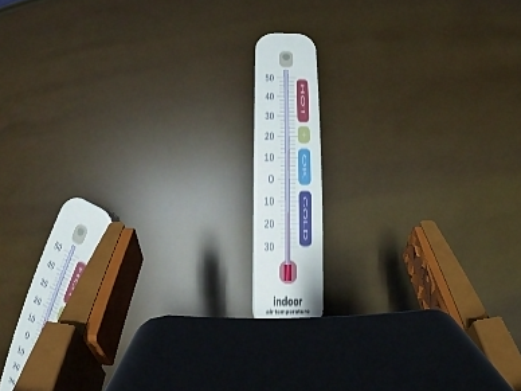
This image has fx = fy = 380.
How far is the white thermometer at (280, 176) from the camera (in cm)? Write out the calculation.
Real size: about 3.0 cm
Edge pixels: (254, 176), (321, 176)
Size in the image = 321 - 254 = 67 px
Depth = focal length * real size / size in the image = 380 * 3.0 / 67 = 17.0 cm
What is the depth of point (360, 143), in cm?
18.3
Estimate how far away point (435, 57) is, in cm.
19.5
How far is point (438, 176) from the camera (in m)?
0.179
